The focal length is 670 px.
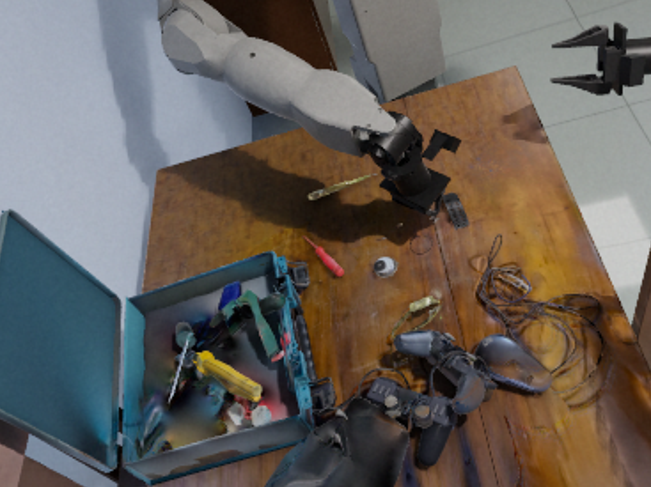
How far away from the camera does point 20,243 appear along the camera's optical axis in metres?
0.987

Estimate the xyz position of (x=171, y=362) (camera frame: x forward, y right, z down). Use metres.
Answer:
(1.134, -0.265, 0.204)

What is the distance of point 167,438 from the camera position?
1.050 m

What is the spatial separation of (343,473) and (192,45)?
0.729m

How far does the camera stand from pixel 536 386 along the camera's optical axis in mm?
952

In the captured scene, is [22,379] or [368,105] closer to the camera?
[22,379]

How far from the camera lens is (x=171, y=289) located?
46.76 inches

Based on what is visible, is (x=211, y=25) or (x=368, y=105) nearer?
(x=368, y=105)

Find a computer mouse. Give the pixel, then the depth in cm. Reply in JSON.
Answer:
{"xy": [520, 363], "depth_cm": 96.6}

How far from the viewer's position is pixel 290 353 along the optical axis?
1.027 m

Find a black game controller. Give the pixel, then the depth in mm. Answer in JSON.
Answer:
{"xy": [440, 418], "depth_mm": 941}

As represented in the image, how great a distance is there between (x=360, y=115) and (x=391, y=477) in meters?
0.516

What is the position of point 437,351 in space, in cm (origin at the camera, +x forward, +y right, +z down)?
(99.0, 16.2, 15.8)

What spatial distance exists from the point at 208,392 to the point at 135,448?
141 mm

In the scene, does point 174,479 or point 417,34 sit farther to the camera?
point 417,34

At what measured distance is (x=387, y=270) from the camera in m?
1.160

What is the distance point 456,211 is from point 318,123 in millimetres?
327

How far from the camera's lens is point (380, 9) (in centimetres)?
139.1

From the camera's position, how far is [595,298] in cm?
103.3
